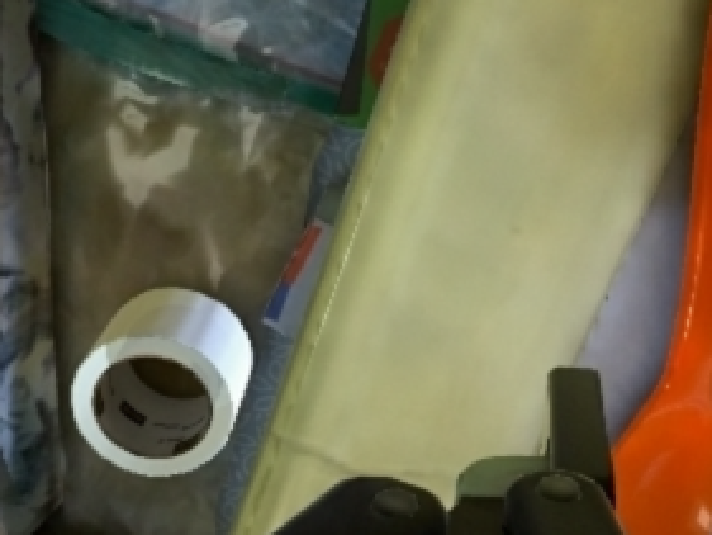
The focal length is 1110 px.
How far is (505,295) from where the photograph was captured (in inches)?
9.26

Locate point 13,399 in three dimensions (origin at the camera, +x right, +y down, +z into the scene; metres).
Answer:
(-0.129, 0.052, 0.449)

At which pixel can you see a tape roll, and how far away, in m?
(110, 419), 0.430 m

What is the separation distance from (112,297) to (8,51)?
0.100 meters

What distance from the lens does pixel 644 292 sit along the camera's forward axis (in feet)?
0.776

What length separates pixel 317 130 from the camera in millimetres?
431

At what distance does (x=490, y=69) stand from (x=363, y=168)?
0.104 feet

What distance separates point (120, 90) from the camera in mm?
429

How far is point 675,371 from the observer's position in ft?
0.753

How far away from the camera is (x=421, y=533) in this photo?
0.113 metres

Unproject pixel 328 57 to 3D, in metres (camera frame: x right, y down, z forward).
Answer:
(-0.009, -0.076, 0.418)

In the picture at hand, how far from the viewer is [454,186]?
22.3 cm

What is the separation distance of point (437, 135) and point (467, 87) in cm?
1.1

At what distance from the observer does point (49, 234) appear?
44.8 centimetres

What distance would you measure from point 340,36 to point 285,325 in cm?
10.7
